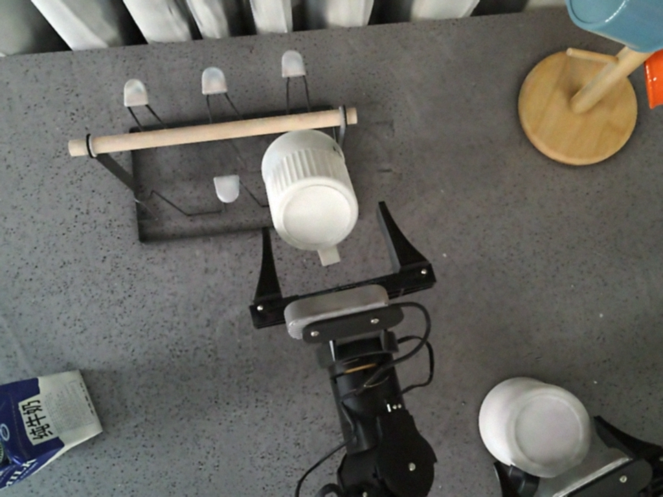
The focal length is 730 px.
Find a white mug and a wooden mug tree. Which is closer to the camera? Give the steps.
White mug: at (318, 199), depth ≈ 63.1 cm
Wooden mug tree: at (580, 105), depth ≈ 78.3 cm
Compare the depths: 63.1 < 78.3
Closer to the camera: white mug
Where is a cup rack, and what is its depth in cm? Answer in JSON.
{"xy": [147, 139], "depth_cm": 61.9}
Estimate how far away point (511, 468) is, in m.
0.746
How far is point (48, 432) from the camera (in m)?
0.640
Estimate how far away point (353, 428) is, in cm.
56.6
